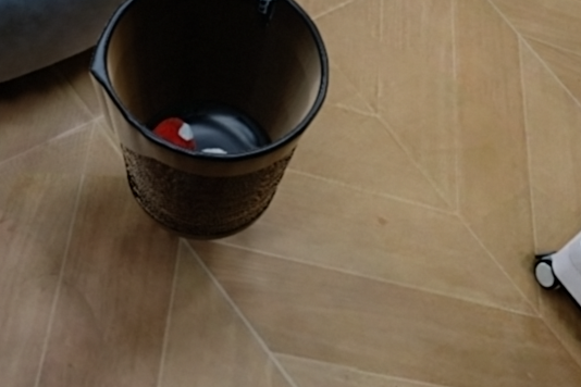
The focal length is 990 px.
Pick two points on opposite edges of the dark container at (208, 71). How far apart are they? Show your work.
Physical size ~ 23.7 cm
Edges: (106, 23), (313, 121)
Apparent size = sqrt((313 - 106)**2 + (121 - 23)**2) = 229 px
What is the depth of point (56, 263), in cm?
122.8
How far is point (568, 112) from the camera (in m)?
1.792
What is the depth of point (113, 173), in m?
1.327
